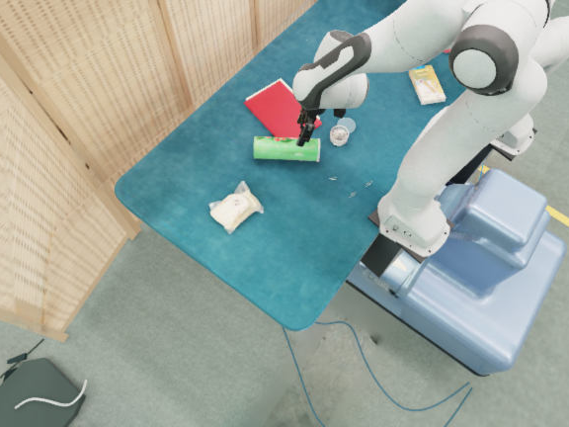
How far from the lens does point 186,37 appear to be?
58.40 inches

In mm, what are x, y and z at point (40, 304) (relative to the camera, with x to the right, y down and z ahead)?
(-860, 322, 1562)

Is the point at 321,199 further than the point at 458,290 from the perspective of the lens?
No

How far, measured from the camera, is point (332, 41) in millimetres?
965

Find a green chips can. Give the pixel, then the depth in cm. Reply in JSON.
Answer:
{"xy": [283, 148], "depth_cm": 127.5}

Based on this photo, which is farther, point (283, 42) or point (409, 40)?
point (283, 42)

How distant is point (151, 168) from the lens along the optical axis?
1310 mm

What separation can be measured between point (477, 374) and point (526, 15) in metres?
1.393

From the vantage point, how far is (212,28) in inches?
62.52

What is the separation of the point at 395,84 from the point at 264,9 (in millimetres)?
720

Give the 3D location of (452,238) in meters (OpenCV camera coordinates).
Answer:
(0.554, 0.083, 1.361)

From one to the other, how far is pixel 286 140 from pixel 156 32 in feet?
1.769

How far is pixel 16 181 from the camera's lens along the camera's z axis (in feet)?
4.070

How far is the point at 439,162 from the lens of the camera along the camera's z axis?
863 millimetres

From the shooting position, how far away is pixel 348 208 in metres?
1.263

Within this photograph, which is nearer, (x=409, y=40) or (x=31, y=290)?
(x=409, y=40)

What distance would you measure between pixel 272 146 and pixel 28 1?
2.202 ft

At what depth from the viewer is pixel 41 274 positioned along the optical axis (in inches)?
59.23
